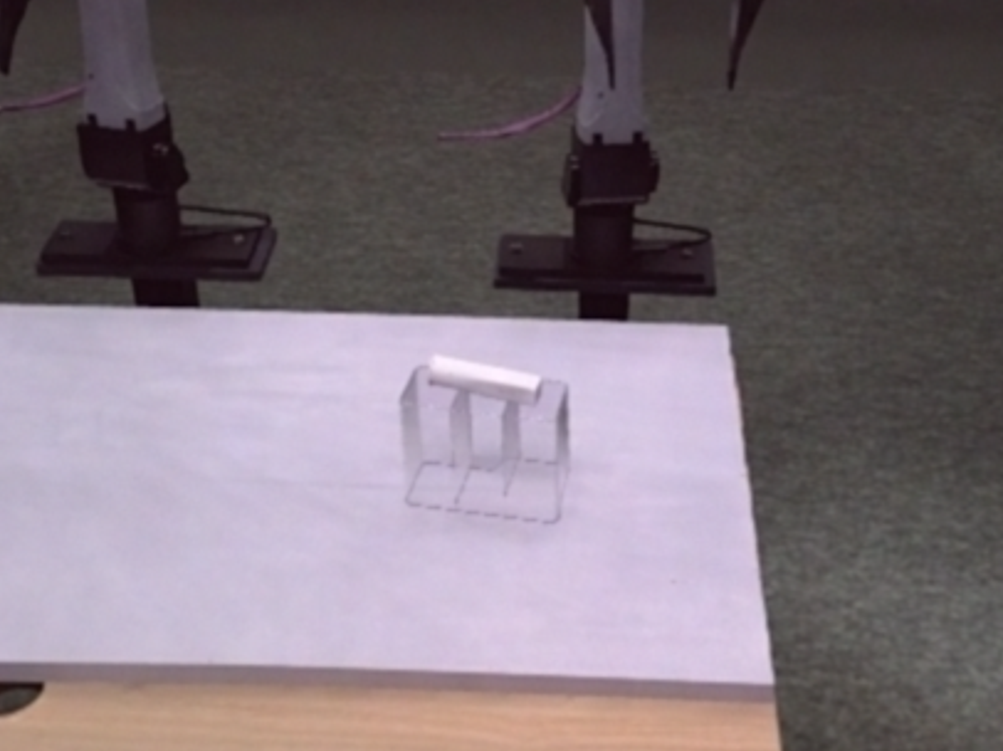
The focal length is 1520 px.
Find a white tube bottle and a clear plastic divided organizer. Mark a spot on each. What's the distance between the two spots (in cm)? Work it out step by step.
White tube bottle: at (500, 384), depth ~ 117.9 cm
Clear plastic divided organizer: at (455, 458), depth ~ 120.4 cm
Difference in the image plane ~ 6.8 cm
Depth difference = 120.4 - 117.9 = 2.5 cm
Straight-line distance = sqrt(difference in the image plane**2 + depth difference**2) = sqrt(6.8**2 + 2.5**2) = 7.2 cm
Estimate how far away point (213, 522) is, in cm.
121.7
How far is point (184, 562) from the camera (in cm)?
117.6
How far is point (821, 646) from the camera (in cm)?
203.3
